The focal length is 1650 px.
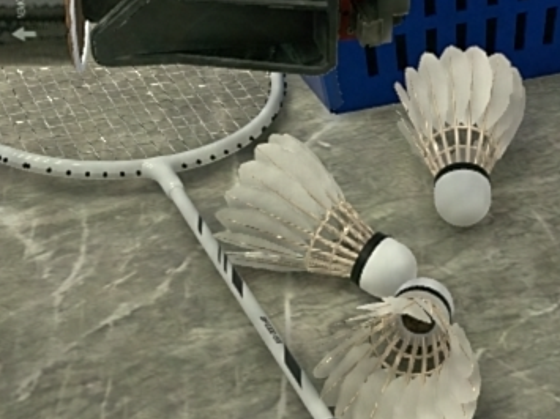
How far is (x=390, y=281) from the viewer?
73.9 centimetres

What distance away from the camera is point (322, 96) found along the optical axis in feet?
2.935

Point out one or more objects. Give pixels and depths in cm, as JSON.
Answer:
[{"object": "white shuttlecock", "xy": [480, 92], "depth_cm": 81.7}]

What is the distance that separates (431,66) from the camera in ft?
2.711

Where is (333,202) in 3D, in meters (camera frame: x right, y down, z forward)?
(0.024, -0.003, 0.753)

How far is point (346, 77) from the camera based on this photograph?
874 mm

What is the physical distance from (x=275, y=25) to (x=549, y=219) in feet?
0.965

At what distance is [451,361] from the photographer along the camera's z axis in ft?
2.259

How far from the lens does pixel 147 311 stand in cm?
74.7

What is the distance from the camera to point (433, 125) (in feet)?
2.686

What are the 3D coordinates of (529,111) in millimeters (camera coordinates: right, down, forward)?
(131, -52, 894)

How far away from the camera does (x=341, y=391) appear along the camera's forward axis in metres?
0.678
